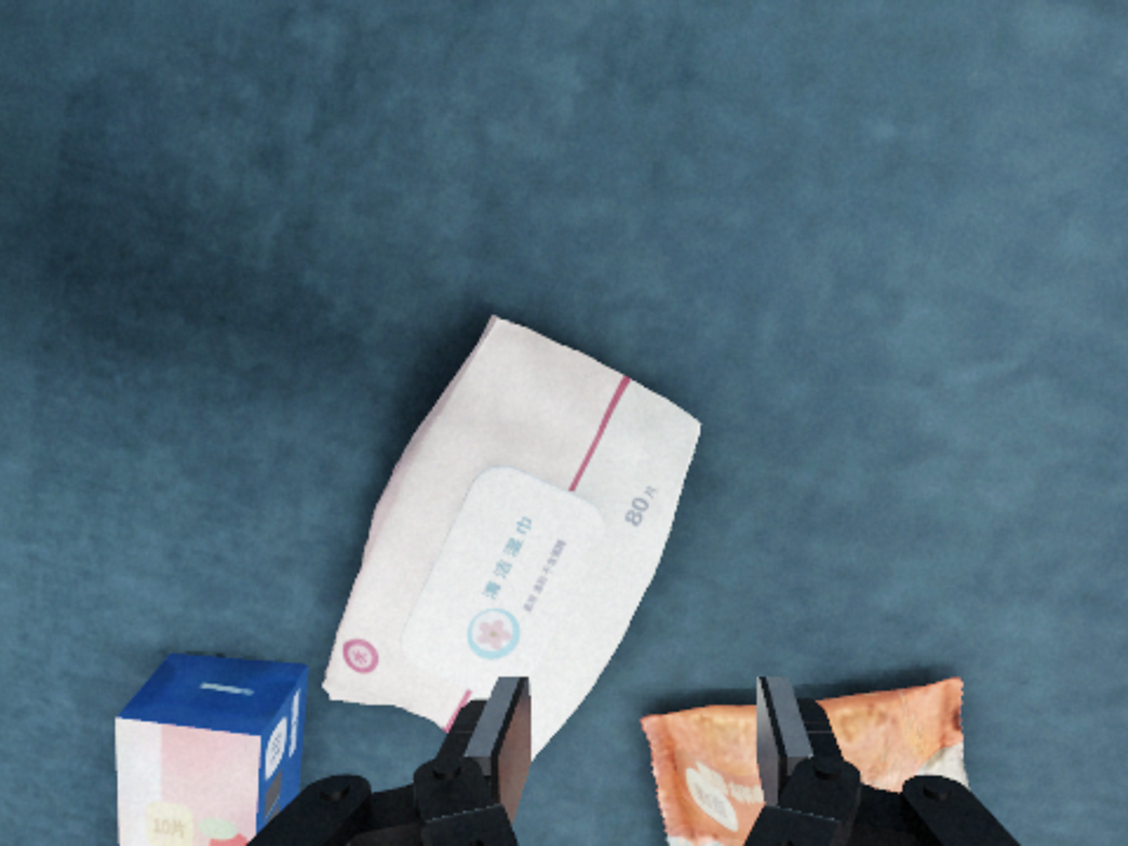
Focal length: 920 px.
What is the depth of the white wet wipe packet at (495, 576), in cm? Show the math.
Physical size ≈ 15.7 cm
Opposite edges: (426, 716), (602, 364)
Size in the image = √((602 - 426)² + (716 - 364)²) = 394 px
Distance = focal length × physical size / size in the image = 920 × 15.7 / 394 = 36.7 cm
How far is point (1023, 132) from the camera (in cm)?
32.8
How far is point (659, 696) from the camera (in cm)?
39.5
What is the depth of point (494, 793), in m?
0.175
